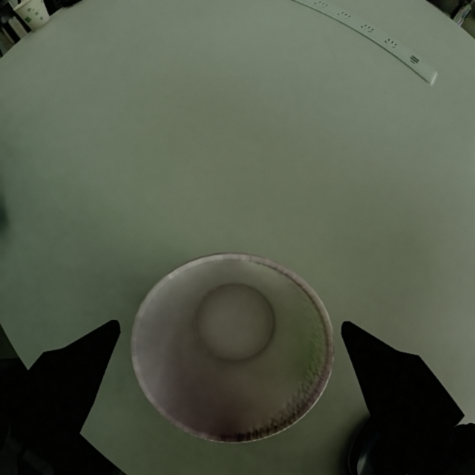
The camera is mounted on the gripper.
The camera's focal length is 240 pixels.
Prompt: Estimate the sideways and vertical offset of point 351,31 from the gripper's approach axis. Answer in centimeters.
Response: To center point 351,31 on the tool axis, the gripper moves 16.4 cm right and 27.7 cm up.

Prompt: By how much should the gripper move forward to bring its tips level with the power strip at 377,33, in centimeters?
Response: The axial distance from the jaws to the power strip at 377,33 is 22.1 cm.

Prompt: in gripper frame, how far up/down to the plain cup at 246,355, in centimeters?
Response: The TCP, moving up or down in the tool frame to center on the plain cup at 246,355, needs to go 5.8 cm down.

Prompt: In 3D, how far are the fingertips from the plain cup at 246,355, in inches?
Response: The plain cup at 246,355 lies roughly 2.8 in from the fingertips.

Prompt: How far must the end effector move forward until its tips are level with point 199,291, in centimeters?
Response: For the fingertips to be even with point 199,291, the arm must advance 3.6 cm.

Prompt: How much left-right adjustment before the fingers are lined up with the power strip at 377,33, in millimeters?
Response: Relative to the jaws, the side-to-side position of the power strip at 377,33 is 213 mm right.

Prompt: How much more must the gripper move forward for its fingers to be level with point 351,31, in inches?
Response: The gripper's remaining advance to be level with point 351,31 is 8.5 in.

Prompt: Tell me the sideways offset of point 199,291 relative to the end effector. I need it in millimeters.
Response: The side offset from the fingertips to point 199,291 works out to 19 mm left.

